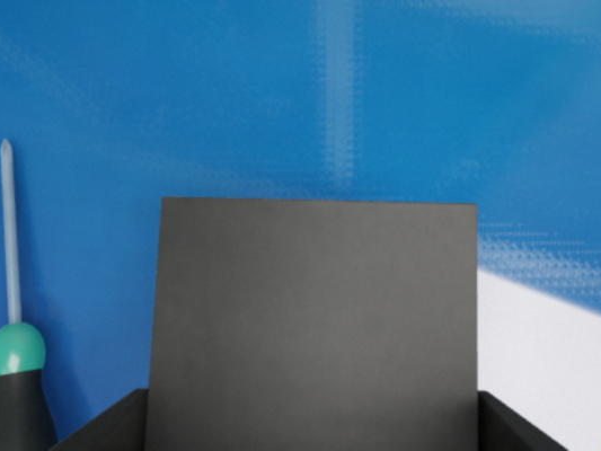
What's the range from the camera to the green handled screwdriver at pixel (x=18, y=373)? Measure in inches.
It's about 6.9 in away.
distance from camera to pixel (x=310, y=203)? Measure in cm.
That's 10.9 cm.
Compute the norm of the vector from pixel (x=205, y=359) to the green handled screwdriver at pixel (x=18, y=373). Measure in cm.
Close to 10.4 cm.
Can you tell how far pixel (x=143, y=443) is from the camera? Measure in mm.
It's 106 mm away.
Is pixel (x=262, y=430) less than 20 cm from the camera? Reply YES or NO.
YES
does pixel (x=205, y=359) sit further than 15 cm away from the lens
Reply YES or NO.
NO
